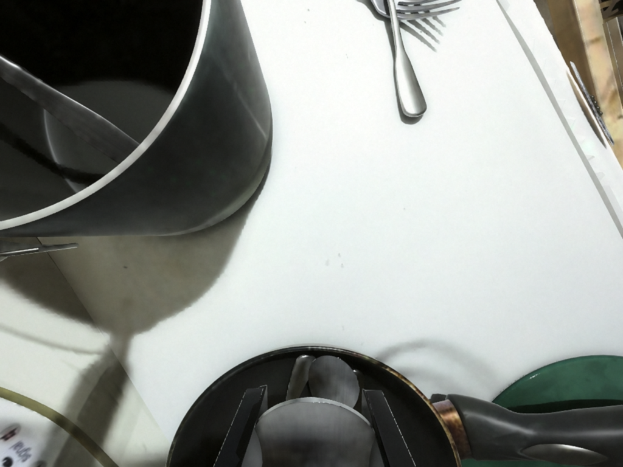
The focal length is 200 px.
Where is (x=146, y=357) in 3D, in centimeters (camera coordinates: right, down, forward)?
(-14.0, 10.6, 17.4)

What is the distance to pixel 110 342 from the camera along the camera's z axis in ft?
0.571

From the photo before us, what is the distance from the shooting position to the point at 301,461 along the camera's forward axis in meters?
0.070

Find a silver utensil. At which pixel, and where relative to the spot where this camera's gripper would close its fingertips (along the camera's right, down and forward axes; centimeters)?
(416, 104), offset (8.0, -16.3, 8.3)

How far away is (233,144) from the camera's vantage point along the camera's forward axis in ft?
0.350

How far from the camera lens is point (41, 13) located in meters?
0.141

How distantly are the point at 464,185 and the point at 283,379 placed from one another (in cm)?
21.9

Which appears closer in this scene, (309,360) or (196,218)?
(196,218)

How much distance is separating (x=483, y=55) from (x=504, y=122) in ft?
0.179

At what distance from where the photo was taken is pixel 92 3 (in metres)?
0.150

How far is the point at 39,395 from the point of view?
140 millimetres

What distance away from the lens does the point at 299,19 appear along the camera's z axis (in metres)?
0.162

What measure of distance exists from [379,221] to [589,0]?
498mm

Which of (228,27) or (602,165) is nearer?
(228,27)

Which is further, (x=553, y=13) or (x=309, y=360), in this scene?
(x=553, y=13)

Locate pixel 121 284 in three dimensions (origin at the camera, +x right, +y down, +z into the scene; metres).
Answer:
(-0.159, 0.043, 0.172)

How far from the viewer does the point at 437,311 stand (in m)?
0.171

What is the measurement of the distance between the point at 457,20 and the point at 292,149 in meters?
0.163
